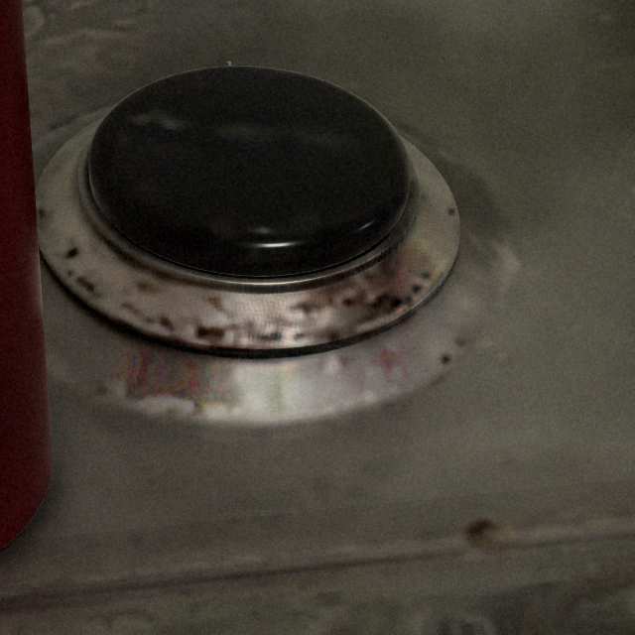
Depth to the surface at (70, 10), please. Give it in mm. Write numbers in words. Four hundred fifty-four millimetres
Which one is more in the foreground, the surface at (230, 133) or the surface at (354, 629)? The surface at (354, 629)
What's the as-the-crow-flies distance from the surface at (621, 339) to the black burner cap seen at (234, 209)? Give it in mm. Write numbers in words. Ninety-seven millimetres
What distance is the black burner cap seen at (234, 209) from the camera at? Give it in mm. Write numbers in words. Three hundred thirty-seven millimetres
